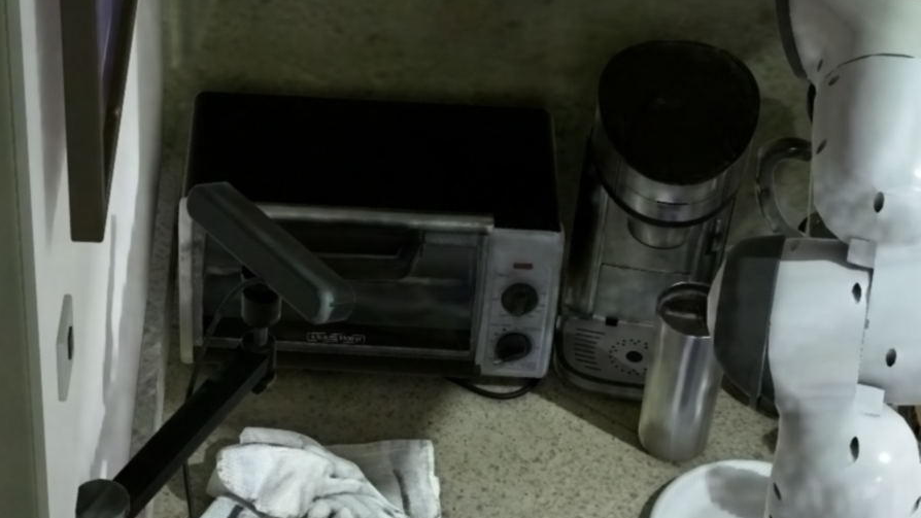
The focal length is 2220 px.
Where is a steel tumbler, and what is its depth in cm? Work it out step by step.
Location: (681, 330)
Endpoints: (672, 461), (697, 281)
Span in pixels = √((697 - 672)² + (461 - 281)²) = 182 px
Real span ≈ 19.7 cm
Depth = focal length · real span / span in pixels = 2220 · 19.7 / 182 = 240.3 cm
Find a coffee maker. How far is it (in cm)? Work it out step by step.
Location: (640, 140)
Endpoints: (615, 397), (691, 40)
Span in pixels = √((691 - 615)² + (397 - 40)²) = 365 px
Real span ≈ 38.6 cm
Depth = focal length · real span / span in pixels = 2220 · 38.6 / 365 = 234.8 cm
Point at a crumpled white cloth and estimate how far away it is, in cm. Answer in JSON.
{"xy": [377, 505], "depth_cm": 216.6}
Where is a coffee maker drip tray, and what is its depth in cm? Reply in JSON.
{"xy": [644, 334], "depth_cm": 242.3}
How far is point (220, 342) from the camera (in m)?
2.317
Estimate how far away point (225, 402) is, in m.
1.752
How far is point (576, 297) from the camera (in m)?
2.428
